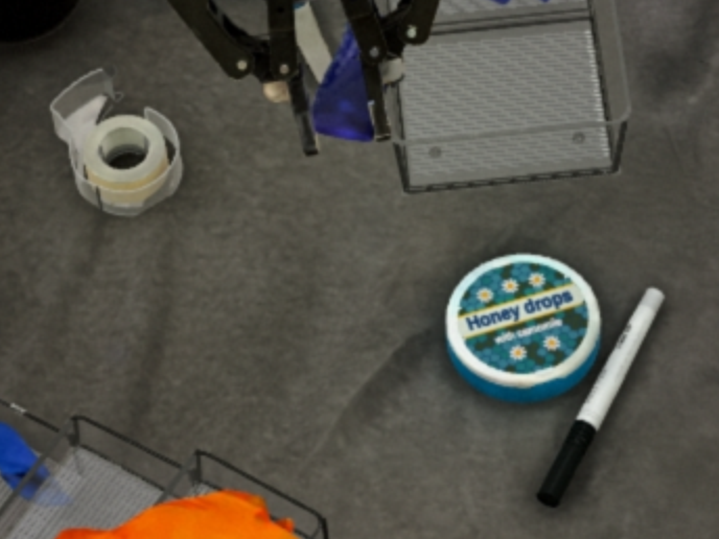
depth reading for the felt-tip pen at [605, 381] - 5.8 feet
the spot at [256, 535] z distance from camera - 5.3 feet
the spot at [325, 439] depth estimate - 5.9 feet
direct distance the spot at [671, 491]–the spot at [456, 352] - 0.4 feet
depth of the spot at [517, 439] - 5.8 feet
